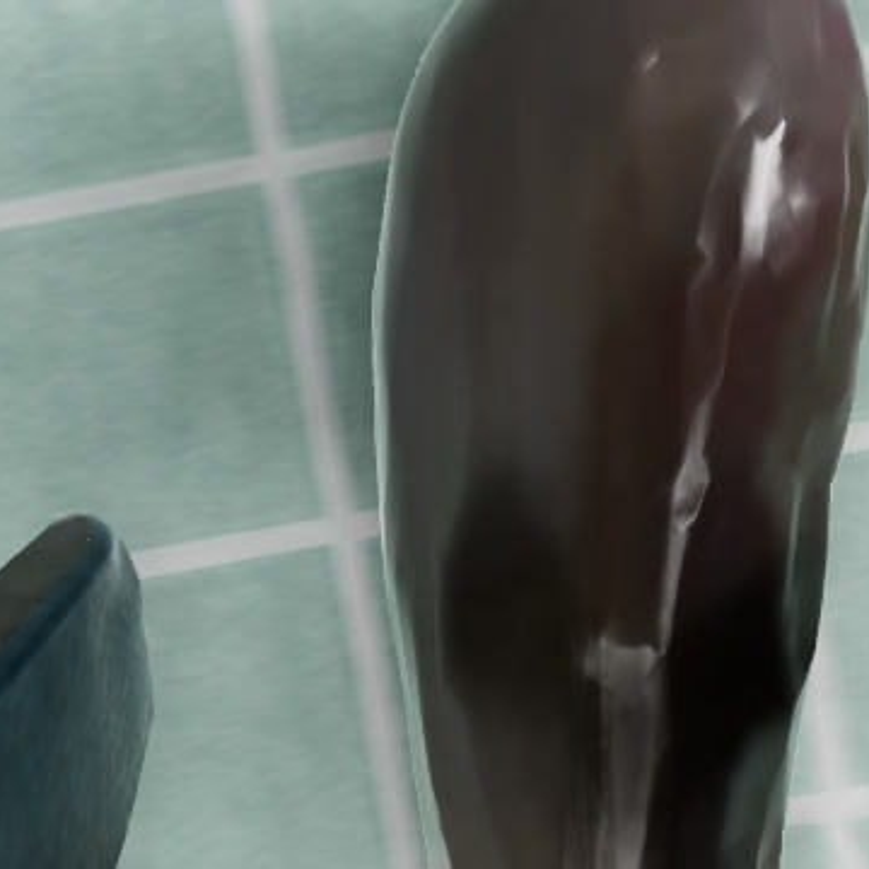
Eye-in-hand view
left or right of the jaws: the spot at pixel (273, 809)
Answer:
Left.
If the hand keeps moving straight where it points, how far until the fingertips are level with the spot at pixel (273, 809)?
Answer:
Approx. 16 millimetres.
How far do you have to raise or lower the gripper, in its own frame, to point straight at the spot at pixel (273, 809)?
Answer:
36 millimetres down.
